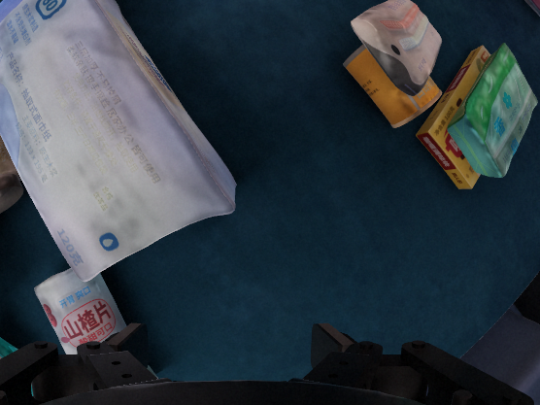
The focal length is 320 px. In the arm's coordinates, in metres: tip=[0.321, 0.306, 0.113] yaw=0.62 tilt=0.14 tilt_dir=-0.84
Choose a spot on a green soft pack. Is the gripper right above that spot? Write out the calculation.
Green soft pack: at (499, 106)
Where the gripper would land: (227, 279)
Error right in the image ≈ 0.239 m
Error up in the image ≈ 0.159 m
Image right, in the arm's axes = (cos(yaw), sin(yaw)) = (cos(0.62), sin(0.62)) = (0.814, 0.581)
Image up, in the arm's axes = (-sin(yaw), cos(yaw)) = (-0.581, 0.814)
Move = error right · image right + error up · image up = 0.239 · (0.814, 0.581) + 0.159 · (-0.581, 0.814) = (0.102, 0.268) m
Goal = tip + move = (0.321, 0.306) + (0.102, 0.268) = (0.423, 0.574) m
Distance to move = √(0.102² + 0.268²) = 0.287 m
Lined up (within 0.02 m)? 0.287 ≥ 0.02, so no
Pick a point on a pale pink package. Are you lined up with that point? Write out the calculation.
Pale pink package: at (404, 31)
Where the gripper would land: (227, 279)
Error right in the image ≈ 0.130 m
Error up in the image ≈ 0.198 m
Image right, in the arm's axes = (cos(yaw), sin(yaw)) = (cos(0.62), sin(0.62)) = (0.814, 0.581)
Image up, in the arm's axes = (-sin(yaw), cos(yaw)) = (-0.581, 0.814)
Move = error right · image right + error up · image up = 0.130 · (0.814, 0.581) + 0.198 · (-0.581, 0.814) = (-0.009, 0.237) m
Goal = tip + move = (0.321, 0.306) + (-0.009, 0.237) = (0.312, 0.543) m
Distance to move = √((-0.009)² + 0.237²) = 0.237 m
Lined up (within 0.02 m)? 0.237 ≥ 0.02, so no
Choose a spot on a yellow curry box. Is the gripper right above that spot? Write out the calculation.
Yellow curry box: at (477, 57)
Where the gripper would land: (227, 279)
Error right in the image ≈ 0.260 m
Error up in the image ≈ 0.226 m
Image right, in the arm's axes = (cos(yaw), sin(yaw)) = (cos(0.62), sin(0.62)) = (0.814, 0.581)
Image up, in the arm's axes = (-sin(yaw), cos(yaw)) = (-0.581, 0.814)
Move = error right · image right + error up · image up = 0.260 · (0.814, 0.581) + 0.226 · (-0.581, 0.814) = (0.080, 0.335) m
Goal = tip + move = (0.321, 0.306) + (0.080, 0.335) = (0.401, 0.641) m
Distance to move = √(0.080² + 0.335²) = 0.344 m
Lined up (within 0.02 m)? 0.344 ≥ 0.02, so no
